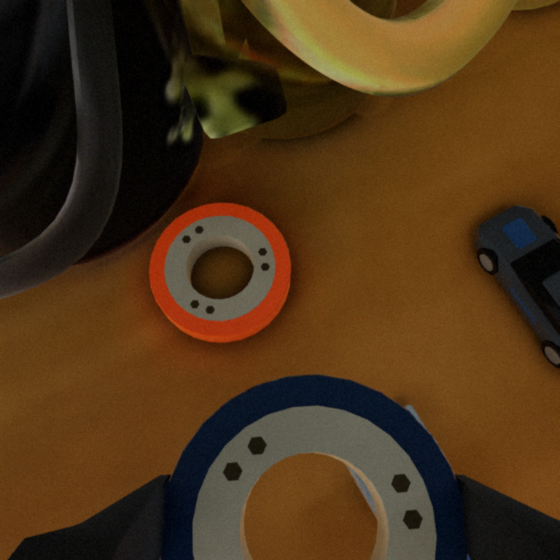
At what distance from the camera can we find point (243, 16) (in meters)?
0.181

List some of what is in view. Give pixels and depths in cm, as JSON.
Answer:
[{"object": "orange tape roll", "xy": [176, 251], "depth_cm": 21.6}, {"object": "navy tape roll", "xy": [383, 442], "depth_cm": 10.2}]

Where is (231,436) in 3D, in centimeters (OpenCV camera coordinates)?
(-0.9, 2.8, 10.2)

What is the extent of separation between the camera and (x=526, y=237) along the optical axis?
216 millimetres

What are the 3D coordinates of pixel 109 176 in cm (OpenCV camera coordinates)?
(-3.5, -2.2, 12.0)

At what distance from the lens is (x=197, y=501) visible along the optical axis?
99mm

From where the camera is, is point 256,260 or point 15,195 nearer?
point 15,195

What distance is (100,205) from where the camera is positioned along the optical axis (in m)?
0.119

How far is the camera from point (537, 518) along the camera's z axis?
0.080 meters

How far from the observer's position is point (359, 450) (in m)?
0.101

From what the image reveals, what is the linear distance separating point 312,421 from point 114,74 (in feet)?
0.285

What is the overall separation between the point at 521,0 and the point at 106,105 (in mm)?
212

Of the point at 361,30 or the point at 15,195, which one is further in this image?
the point at 15,195

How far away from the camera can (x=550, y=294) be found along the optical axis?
0.202 meters

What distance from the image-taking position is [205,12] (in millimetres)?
183

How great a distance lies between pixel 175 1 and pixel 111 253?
97 millimetres

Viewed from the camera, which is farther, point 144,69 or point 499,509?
point 144,69

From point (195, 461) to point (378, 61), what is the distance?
0.364 ft
